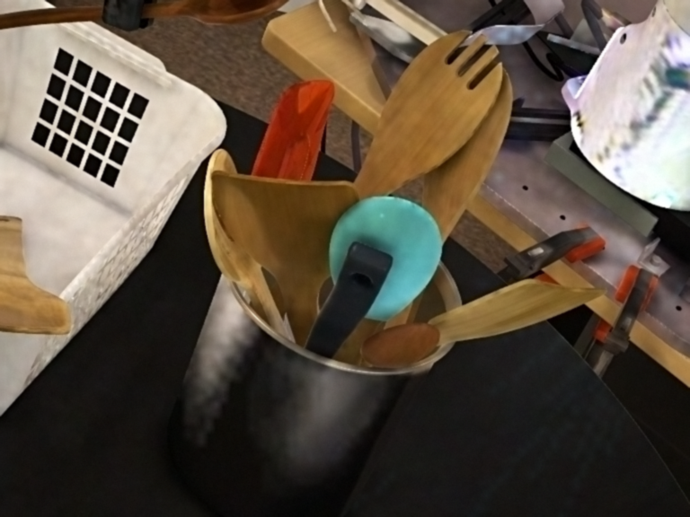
In this image, the depth of the wooden spatula seen at 295,221 is roughly 96.1 cm.
Comparing the wooden fork seen at 423,124 with the spot at pixel 623,78, the nearer to the camera is the wooden fork seen at 423,124.
The range from the camera to the white plastic basket seen at 96,248 is 126.4 cm.
Taking depth into account, the orange spatula seen at 302,124 and the spot at pixel 458,34 are 10.5 cm apart.
